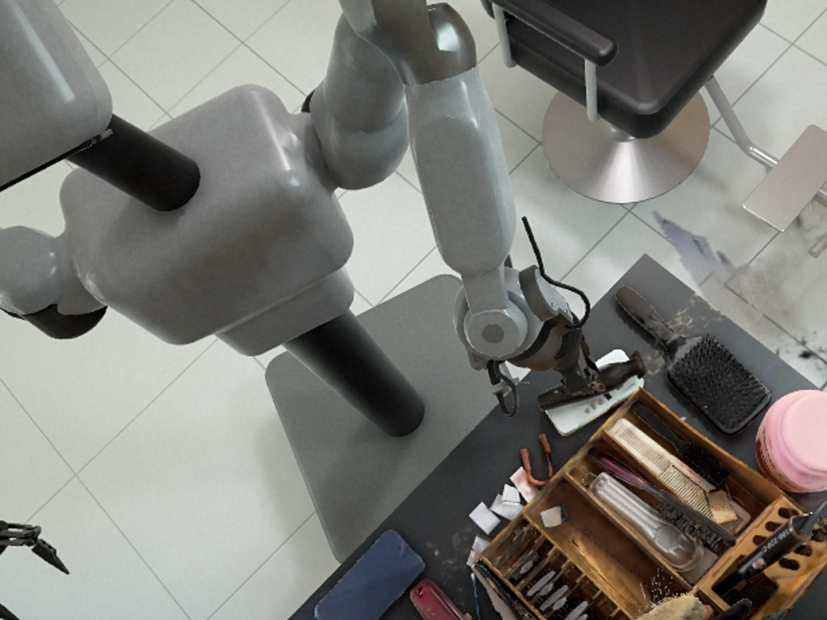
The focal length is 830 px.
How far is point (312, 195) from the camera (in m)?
0.975
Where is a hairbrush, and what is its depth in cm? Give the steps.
Location: (608, 464)
Endpoints: (587, 452), (727, 545)
Span in the image = √((727 - 587)² + (545 - 452)²) = 168 px
Actual span ≈ 22.4 cm
Depth = focal length × actual span / span in the image = 830 × 22.4 / 168 = 110.7 cm
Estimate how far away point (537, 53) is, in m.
1.931
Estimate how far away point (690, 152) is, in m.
2.347
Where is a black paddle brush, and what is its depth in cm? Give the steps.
Location: (705, 373)
Endpoints: (620, 287), (752, 420)
Span in the image = √((752 - 620)² + (420 - 287)²) = 187 px
Actual span ≈ 26.1 cm
Depth = focal length × actual span / span in the image = 830 × 26.1 / 187 = 115.8 cm
